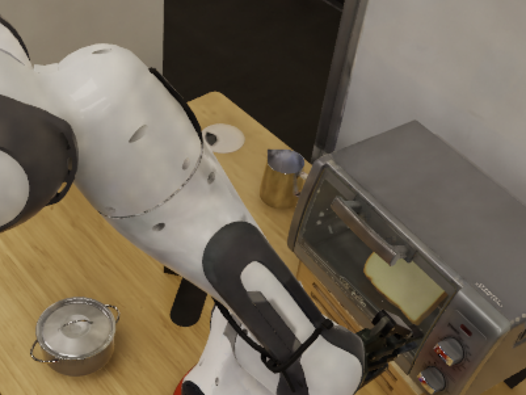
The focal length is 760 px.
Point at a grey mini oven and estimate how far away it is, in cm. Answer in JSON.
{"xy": [474, 274], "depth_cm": 100.6}
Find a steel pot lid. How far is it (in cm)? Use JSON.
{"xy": [70, 316], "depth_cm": 118.1}
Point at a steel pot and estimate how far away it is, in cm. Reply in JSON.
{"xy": [74, 365], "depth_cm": 115.1}
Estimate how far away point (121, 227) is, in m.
0.639
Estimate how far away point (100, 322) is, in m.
1.181
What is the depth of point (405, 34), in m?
1.439
